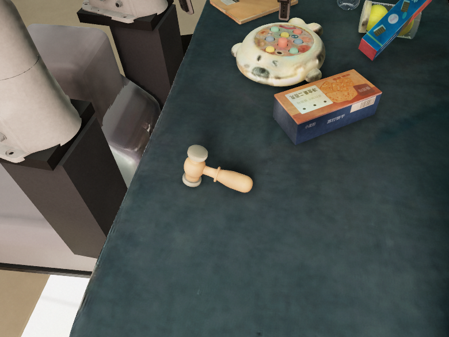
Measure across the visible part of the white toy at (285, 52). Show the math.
Real size ≈ 20.7 cm
Edge pixels: (236, 59), (324, 47)
Apparent size = √((324 − 236)² + (59 − 47)²) = 89 px
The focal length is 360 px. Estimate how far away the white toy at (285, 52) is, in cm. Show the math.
Distance from the camera = focal length × real size ÷ apparent size = 360 × 20.7 ÷ 89 = 83.7 cm
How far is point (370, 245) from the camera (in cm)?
58.7
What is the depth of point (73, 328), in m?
0.499
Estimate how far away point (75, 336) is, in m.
0.493
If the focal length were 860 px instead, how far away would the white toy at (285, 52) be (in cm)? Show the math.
Distance from the camera = focal length × real size ÷ apparent size = 860 × 20.7 ÷ 89 = 200.0 cm
